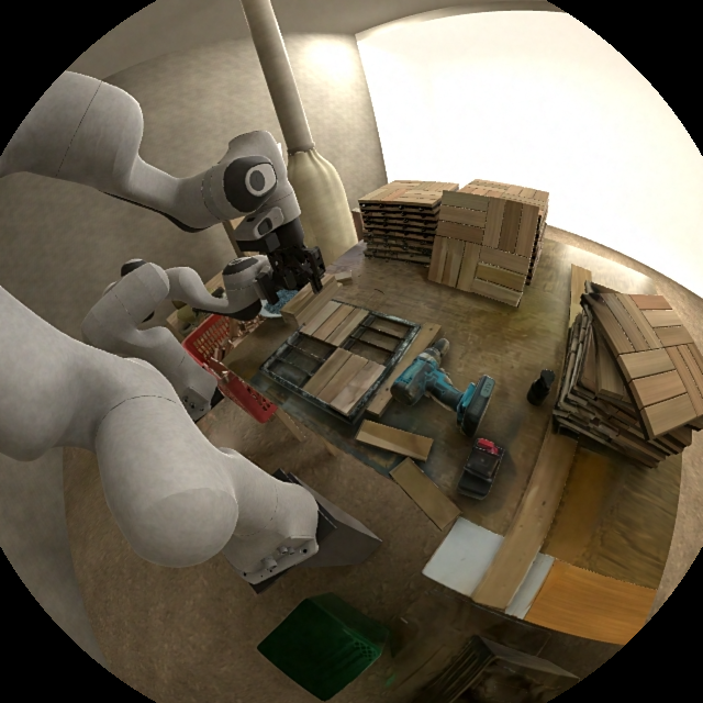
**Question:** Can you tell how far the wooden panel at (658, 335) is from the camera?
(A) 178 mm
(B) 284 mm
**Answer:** B

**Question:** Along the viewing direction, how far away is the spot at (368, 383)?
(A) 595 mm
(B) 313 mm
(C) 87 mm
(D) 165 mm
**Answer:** A

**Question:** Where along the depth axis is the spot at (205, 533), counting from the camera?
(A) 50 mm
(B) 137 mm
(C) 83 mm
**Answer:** B

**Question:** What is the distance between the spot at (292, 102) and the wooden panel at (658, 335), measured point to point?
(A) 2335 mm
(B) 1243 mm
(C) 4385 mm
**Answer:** A

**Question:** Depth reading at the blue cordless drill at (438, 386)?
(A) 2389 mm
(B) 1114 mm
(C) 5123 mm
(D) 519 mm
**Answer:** D

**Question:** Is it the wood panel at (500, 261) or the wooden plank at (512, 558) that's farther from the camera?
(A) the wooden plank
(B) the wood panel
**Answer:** B

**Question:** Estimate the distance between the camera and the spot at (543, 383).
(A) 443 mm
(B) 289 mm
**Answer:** A

